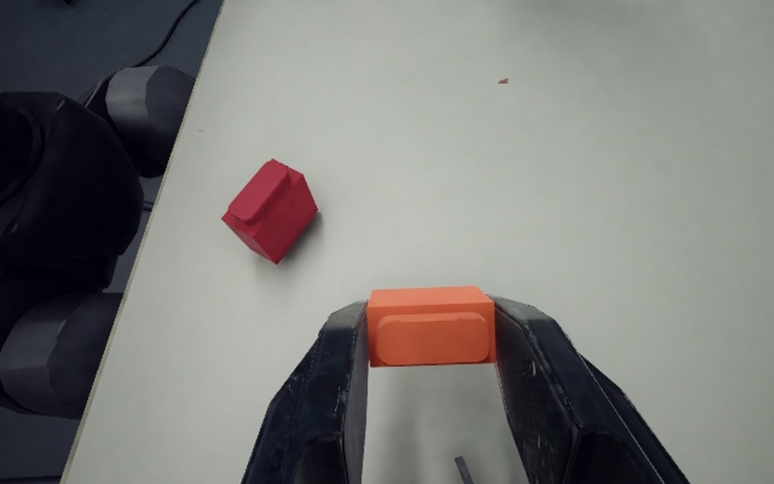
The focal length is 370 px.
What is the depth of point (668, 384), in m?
0.134
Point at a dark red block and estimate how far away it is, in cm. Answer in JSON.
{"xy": [269, 202], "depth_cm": 13.6}
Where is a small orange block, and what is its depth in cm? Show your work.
Location: (426, 323)
Edges: (367, 328), (494, 324)
Apparent size = √((494 - 367)² + (328 - 324)²) = 127 px
True size ≈ 3.1 cm
Distance = focal length · true size / apparent size = 370 · 3.1 / 127 = 9.0 cm
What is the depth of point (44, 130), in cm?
26.0
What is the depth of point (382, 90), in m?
0.198
